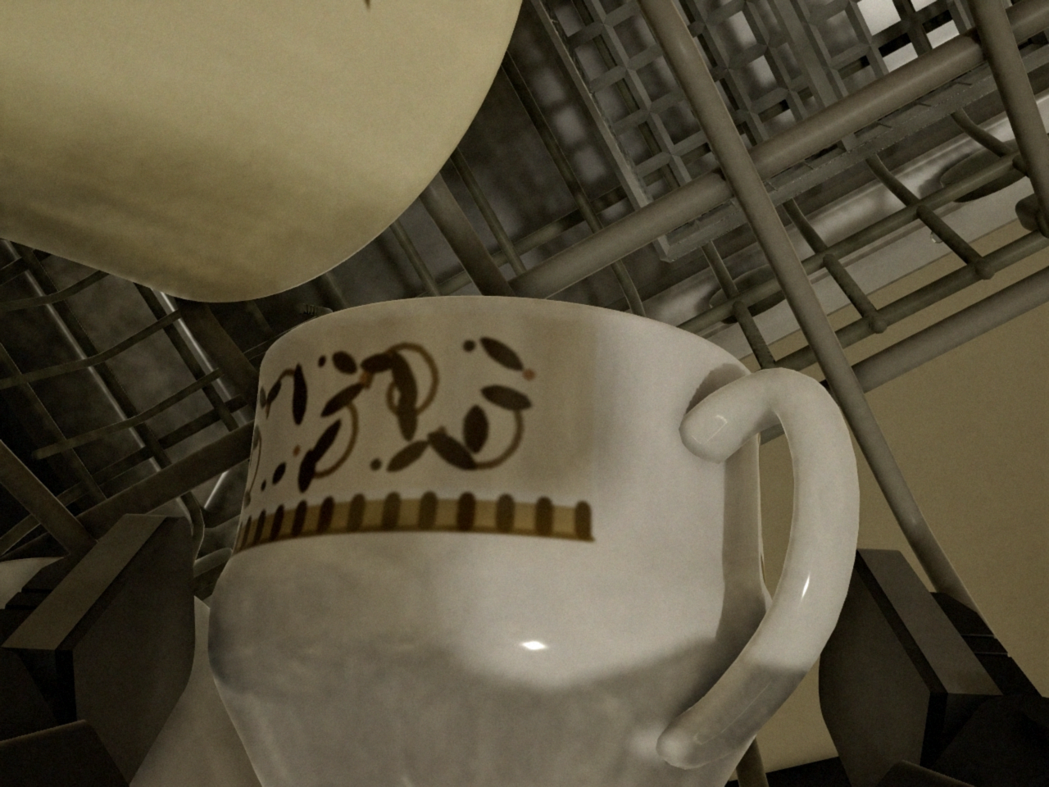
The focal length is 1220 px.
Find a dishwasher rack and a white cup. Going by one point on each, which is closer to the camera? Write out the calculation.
Dishwasher rack: pixel (1014, 27), depth ≈ 15.6 cm
White cup: pixel (513, 492), depth ≈ 12.2 cm
Compare the depths: 12.2 < 15.6
Closer to the camera: white cup
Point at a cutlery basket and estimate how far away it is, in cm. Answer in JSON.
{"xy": [793, 20], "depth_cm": 35.5}
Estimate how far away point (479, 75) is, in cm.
13.2
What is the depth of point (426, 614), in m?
0.117
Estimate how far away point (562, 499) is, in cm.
12.3
